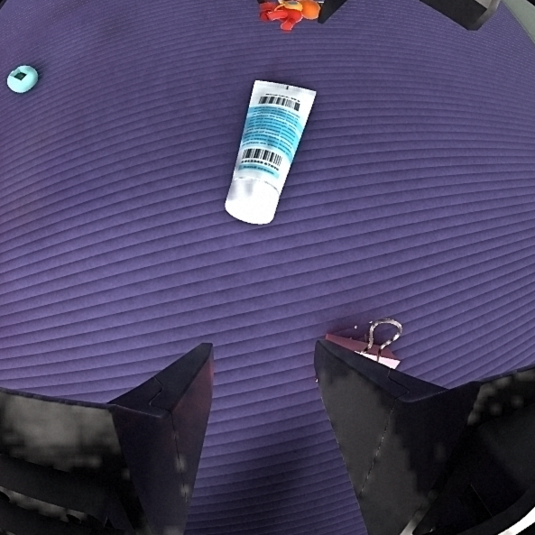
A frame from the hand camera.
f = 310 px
Give the up/down error between the gripper's forward axis and the teal pencil sharpener at (20, 83), measured in the wrist camera view. I need it in m. No need to be exact. Leave out the unit. Positive means up.
0.19

how much up/down does the arm need to go, in the gripper's frame, to face the red animal key ring at (301, 4) straight on
I need it in m. No need to be exact. Leave out the unit. Use signs: + is up.
0.19

Along the tool's pointing axis, how far past the tip is the red animal key ring at (301, 4) (m)? No need to be exact. Leave out the unit.
0.08

What planar move lines the claw up with the point at (5, 205), no forward motion (m)? No need to be exact. Leave out the unit. Positive means right and up.
(-0.21, 0.06)

gripper to the teal pencil sharpener at (20, 83): go left or go right?
left

